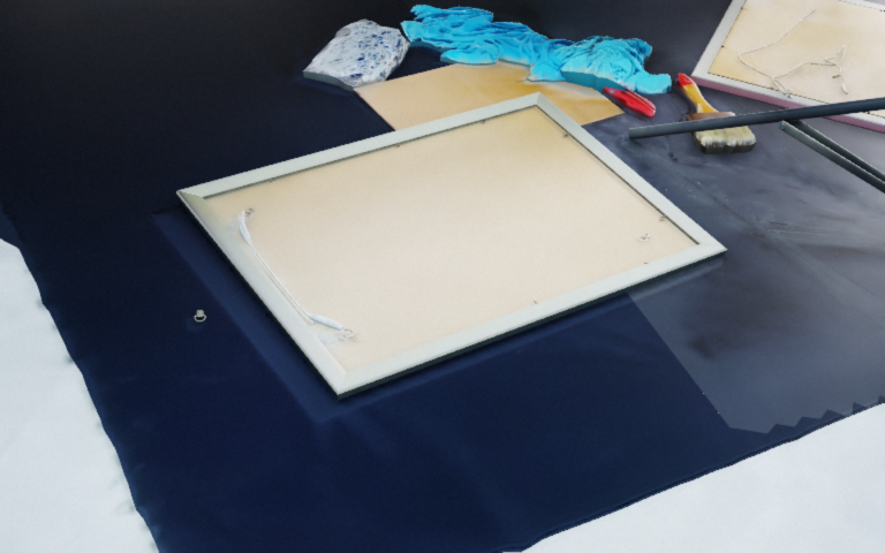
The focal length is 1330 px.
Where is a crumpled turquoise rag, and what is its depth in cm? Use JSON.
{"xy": [582, 60], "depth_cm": 196.5}
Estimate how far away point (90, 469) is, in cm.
132.5
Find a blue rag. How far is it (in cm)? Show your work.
Location: (429, 28)
Edges: (402, 22), (557, 57)
Apparent size = √((557 - 402)² + (57 - 22)²) = 159 px
Actual size ≈ 25.1 cm
Distance from the camera = focal length · actual size / apparent size = 1330 · 25.1 / 159 = 210.0 cm
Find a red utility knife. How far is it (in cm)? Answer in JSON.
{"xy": [633, 105], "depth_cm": 192.7}
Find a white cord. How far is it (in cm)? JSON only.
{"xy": [319, 319], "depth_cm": 149.5}
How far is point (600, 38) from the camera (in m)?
2.03
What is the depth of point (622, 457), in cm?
139.5
